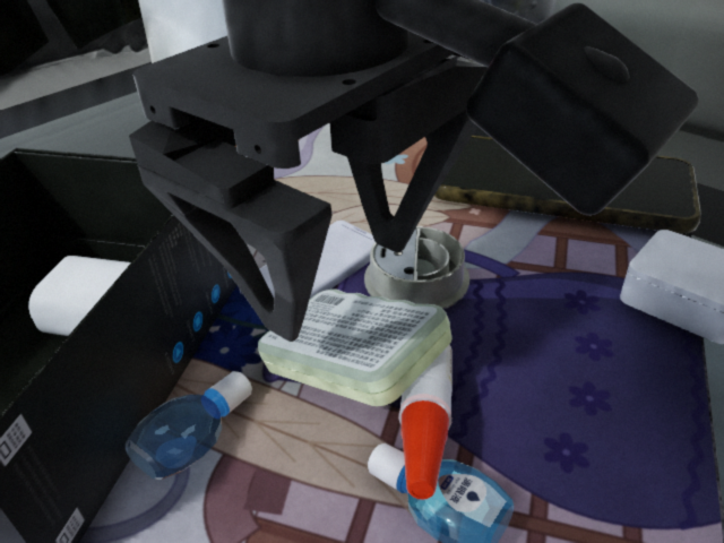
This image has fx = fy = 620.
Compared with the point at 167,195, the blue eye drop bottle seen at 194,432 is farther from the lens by 0.050 m.
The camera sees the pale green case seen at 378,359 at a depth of 0.241 m.
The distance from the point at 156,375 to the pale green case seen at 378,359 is 0.100 m.
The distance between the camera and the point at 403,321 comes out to 0.260 m.
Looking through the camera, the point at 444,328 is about 0.258 m away.
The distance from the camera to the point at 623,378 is 0.279 m.
